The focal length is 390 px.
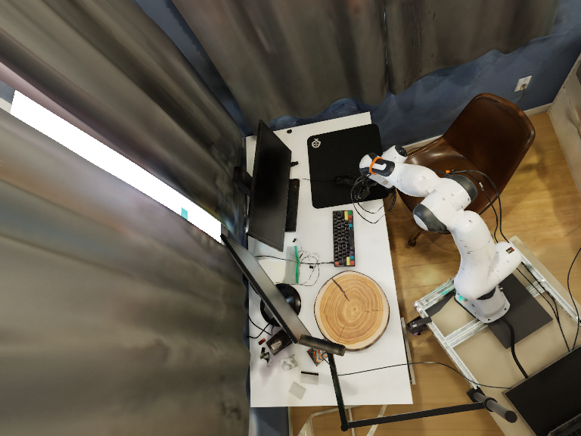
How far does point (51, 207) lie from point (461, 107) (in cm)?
238.0

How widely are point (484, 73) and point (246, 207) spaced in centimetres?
155.5

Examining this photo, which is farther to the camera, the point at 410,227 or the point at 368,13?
the point at 410,227

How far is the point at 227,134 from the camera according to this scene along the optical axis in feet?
5.931

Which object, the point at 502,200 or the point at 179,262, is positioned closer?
the point at 179,262

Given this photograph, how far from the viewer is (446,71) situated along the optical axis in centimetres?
213.2

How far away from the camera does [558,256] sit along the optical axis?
234.8cm

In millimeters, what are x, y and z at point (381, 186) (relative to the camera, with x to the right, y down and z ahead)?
(474, -163, 2022)

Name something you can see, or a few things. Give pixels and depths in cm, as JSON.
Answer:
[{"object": "translucent plastic bag", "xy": [290, 262], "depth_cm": 201.9}, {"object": "black monitor", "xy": [273, 300], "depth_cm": 160.6}, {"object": "round wood-patterned disc", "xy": [352, 297], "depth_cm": 181.4}, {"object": "black keyboard", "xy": [344, 249], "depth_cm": 194.0}]

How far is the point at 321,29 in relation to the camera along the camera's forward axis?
1.668 m

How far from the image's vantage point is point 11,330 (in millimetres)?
732

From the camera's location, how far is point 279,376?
1862 mm

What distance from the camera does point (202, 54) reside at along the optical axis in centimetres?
174.4

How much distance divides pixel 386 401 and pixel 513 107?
1474mm

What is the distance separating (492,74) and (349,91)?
0.878 metres

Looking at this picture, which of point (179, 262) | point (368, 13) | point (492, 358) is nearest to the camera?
point (179, 262)

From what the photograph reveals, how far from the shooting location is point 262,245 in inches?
82.98

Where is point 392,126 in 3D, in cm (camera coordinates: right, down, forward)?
(66.5, -60.1, 254.2)
